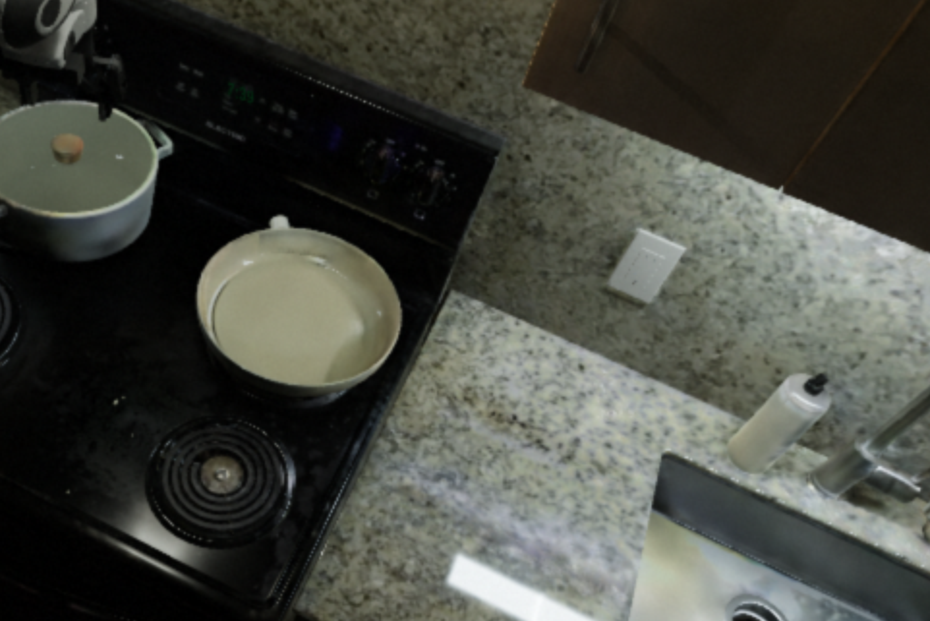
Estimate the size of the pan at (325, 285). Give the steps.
True span ≈ 29.0 cm
Edge pixels: (201, 275), (392, 348)
Span in pixels = √((392 - 201)² + (348 - 275)²) = 204 px
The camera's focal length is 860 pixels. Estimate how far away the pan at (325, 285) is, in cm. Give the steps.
Distance from the camera = focal length × true span / span in pixels = 860 × 29.0 / 204 = 122.3 cm
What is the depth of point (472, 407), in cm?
128.9
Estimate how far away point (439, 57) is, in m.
1.171
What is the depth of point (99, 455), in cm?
105.7
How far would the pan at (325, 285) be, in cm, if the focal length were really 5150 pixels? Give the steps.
Distance from the camera = focal length × true span / span in pixels = 5150 × 29.0 / 204 = 732.1 cm
